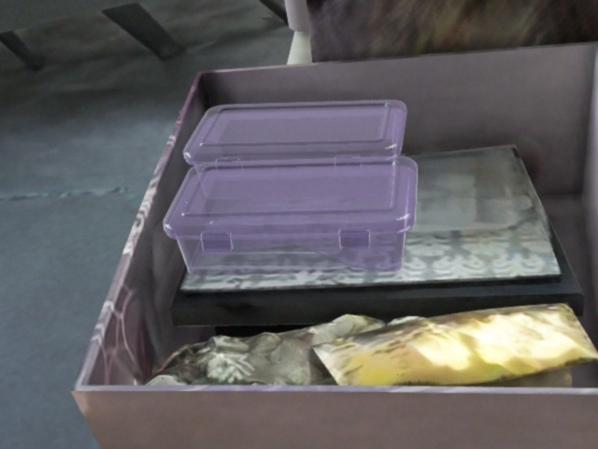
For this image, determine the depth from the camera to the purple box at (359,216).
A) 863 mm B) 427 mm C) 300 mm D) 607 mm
B) 427 mm

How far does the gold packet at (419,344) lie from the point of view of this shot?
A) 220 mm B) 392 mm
B) 392 mm

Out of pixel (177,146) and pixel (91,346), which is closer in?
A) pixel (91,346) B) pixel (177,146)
A) pixel (91,346)

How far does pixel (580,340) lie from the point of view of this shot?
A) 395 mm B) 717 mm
A) 395 mm

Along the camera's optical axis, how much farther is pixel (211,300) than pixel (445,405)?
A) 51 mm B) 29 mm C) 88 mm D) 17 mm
C) 88 mm

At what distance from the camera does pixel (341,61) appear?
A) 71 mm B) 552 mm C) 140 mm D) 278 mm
B) 552 mm

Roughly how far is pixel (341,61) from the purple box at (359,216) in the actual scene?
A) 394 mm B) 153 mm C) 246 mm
B) 153 mm

